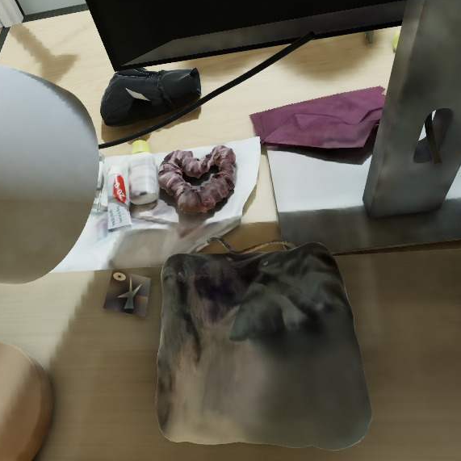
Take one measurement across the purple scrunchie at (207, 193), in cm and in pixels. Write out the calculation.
Physical size ≈ 8.8 cm
Edge pixels: (159, 185), (233, 176)
Apparent size = √((233 − 159)² + (185 − 176)²) = 75 px
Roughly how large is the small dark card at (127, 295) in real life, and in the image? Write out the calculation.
Physical size ≈ 4.2 cm
Edge pixels: (124, 312), (133, 274)
Apparent size = √((133 − 124)² + (312 − 274)²) = 39 px
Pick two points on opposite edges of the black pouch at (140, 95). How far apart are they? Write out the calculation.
Physical size ≈ 14.0 cm
Edge pixels: (101, 102), (200, 86)
Apparent size = √((200 − 101)² + (102 − 86)²) = 100 px
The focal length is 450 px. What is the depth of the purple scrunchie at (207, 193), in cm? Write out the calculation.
Distance from the camera = focal length × physical size / apparent size = 450 × 8.8 / 75 = 52.8 cm
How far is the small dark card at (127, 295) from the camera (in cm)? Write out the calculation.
Distance from the camera = focal length × physical size / apparent size = 450 × 4.2 / 39 = 48.5 cm
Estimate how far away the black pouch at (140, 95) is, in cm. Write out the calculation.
Distance from the camera = focal length × physical size / apparent size = 450 × 14.0 / 100 = 63.0 cm
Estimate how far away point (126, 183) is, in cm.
56.9
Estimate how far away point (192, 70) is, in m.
0.63
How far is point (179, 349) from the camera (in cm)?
40.8
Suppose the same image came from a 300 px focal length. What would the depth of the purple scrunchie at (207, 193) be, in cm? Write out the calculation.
Distance from the camera = focal length × physical size / apparent size = 300 × 8.8 / 75 = 35.2 cm
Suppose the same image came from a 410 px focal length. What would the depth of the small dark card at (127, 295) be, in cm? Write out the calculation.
Distance from the camera = focal length × physical size / apparent size = 410 × 4.2 / 39 = 44.2 cm
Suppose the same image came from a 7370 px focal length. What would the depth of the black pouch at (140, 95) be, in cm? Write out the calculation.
Distance from the camera = focal length × physical size / apparent size = 7370 × 14.0 / 100 = 1031.8 cm
